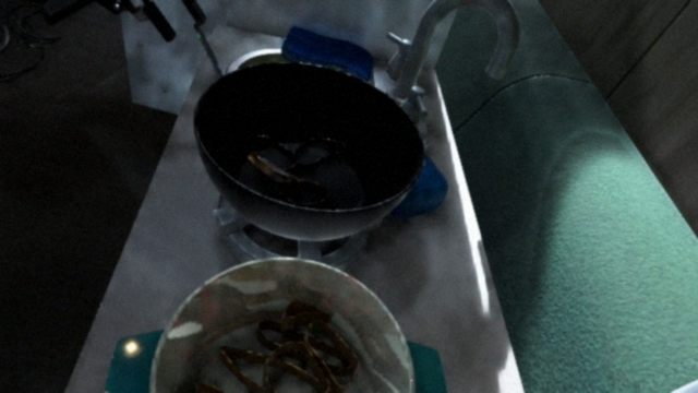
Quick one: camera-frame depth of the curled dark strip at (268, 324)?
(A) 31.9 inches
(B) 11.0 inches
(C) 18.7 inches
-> (B)
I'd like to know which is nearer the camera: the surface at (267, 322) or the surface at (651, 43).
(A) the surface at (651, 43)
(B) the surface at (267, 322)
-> (B)
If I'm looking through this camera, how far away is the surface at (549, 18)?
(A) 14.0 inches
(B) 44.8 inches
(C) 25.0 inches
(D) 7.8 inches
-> (B)
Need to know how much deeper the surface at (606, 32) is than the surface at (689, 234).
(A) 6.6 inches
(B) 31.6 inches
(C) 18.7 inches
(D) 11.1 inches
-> (D)
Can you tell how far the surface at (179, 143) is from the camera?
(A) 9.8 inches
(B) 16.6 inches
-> (B)
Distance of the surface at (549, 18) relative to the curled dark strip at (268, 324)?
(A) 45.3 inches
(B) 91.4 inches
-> (A)
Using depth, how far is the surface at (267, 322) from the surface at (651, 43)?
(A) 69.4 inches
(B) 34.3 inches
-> (B)
